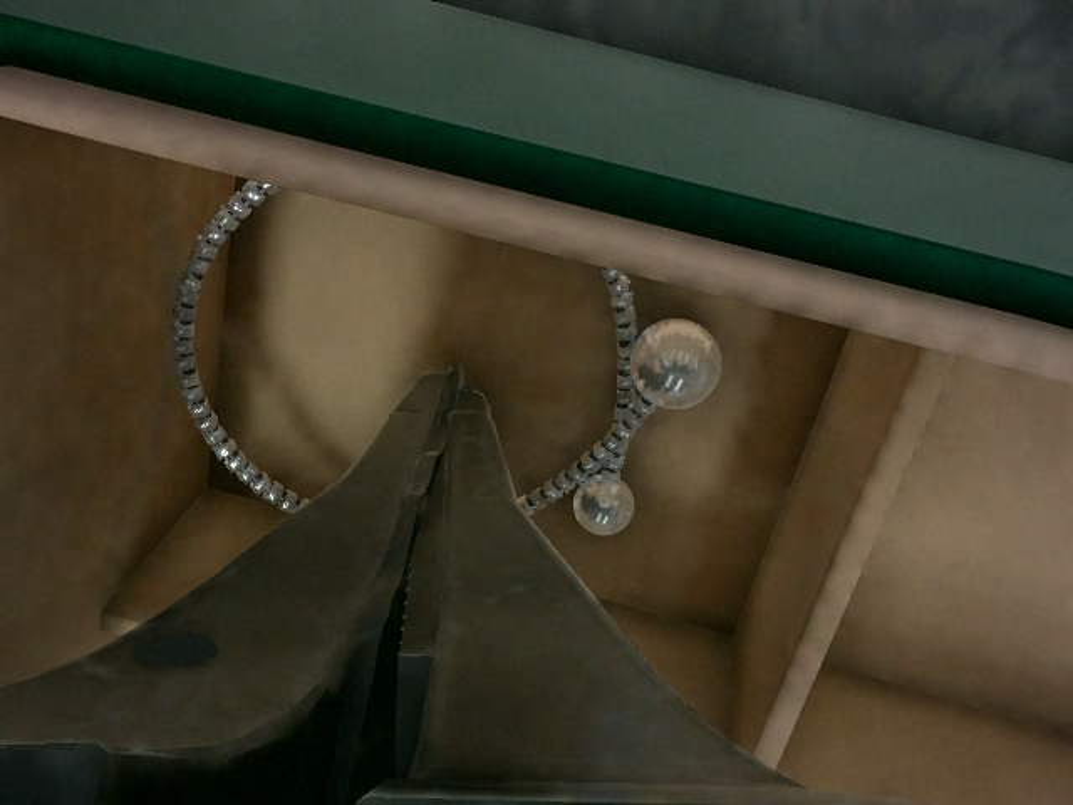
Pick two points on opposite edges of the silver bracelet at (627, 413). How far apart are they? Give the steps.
Physical span ≈ 2.9 cm
Endpoints: (585, 529), (661, 320)
Span in pixels = sqrt((661 - 585)^2 + (529 - 320)^2) = 222 px
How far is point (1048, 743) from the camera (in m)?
0.16
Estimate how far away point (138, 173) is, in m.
0.12
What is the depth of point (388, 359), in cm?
15.0
